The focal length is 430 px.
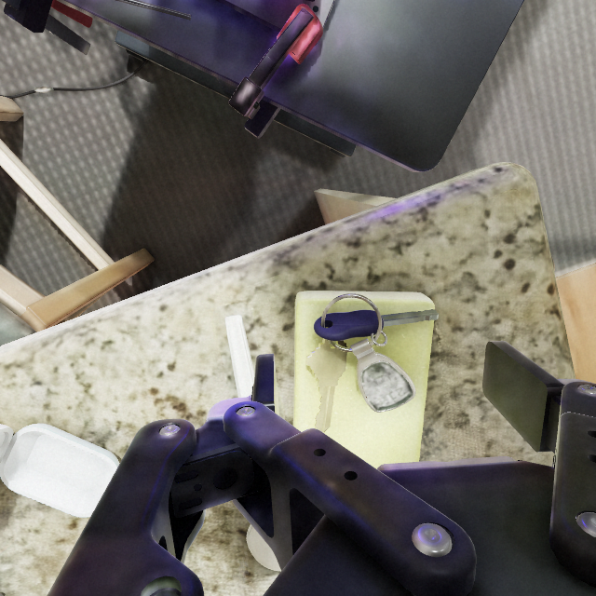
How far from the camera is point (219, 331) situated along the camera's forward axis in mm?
226

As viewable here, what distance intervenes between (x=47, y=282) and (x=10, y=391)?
110.8 centimetres

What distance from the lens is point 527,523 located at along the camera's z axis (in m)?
0.07

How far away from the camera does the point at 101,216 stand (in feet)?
3.77

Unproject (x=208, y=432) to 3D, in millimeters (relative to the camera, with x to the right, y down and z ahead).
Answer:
(-23, 35, 111)

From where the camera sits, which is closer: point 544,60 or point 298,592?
point 298,592

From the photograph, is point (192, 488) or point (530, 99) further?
point (530, 99)

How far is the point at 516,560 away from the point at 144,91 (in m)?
1.23

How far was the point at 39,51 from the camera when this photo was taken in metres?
1.04

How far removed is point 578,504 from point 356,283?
159mm

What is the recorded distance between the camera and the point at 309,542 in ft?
0.24

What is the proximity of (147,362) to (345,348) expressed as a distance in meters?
0.11

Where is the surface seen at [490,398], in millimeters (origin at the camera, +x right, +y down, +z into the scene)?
(70, 36, 155)

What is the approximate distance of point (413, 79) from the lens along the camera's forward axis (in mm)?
408

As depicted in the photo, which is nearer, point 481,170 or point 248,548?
point 481,170

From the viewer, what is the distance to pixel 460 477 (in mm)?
86

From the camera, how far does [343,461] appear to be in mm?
82
